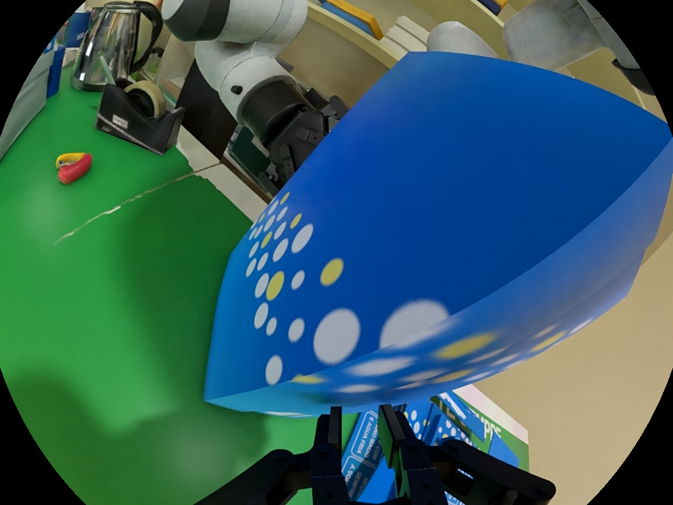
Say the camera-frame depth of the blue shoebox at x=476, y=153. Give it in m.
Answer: Around 0.053 m.
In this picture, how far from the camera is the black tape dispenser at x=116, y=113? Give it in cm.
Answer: I'd estimate 23.2 cm.
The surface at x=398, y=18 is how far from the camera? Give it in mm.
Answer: Around 676 mm.
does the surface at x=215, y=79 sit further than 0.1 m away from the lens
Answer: yes
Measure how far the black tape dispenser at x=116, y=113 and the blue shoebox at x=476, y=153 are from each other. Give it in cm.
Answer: About 47.1 cm apart.
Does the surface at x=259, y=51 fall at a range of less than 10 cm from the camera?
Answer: no
